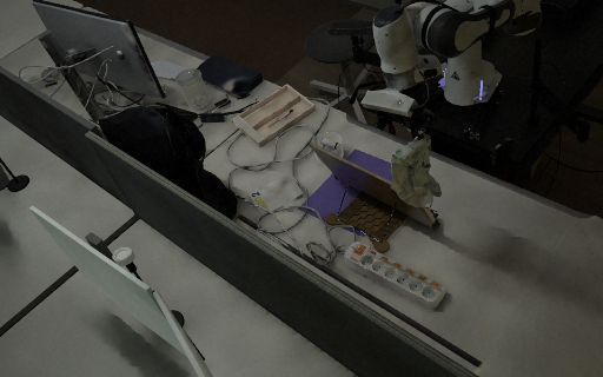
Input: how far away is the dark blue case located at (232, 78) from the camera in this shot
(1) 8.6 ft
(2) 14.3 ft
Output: 1
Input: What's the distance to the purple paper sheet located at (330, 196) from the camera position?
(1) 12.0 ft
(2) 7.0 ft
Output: 2
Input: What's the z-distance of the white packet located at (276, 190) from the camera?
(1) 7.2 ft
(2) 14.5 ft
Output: 1
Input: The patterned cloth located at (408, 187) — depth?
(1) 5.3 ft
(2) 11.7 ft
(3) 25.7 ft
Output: 1
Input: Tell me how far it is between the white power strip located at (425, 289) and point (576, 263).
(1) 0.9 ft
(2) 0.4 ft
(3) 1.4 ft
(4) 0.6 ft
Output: 3
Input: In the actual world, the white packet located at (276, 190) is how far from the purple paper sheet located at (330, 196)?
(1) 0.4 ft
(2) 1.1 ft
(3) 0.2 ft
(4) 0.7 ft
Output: 4
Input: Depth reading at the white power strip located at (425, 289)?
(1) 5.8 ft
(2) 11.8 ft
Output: 1
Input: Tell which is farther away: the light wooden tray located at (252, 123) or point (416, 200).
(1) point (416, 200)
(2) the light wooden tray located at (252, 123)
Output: 2
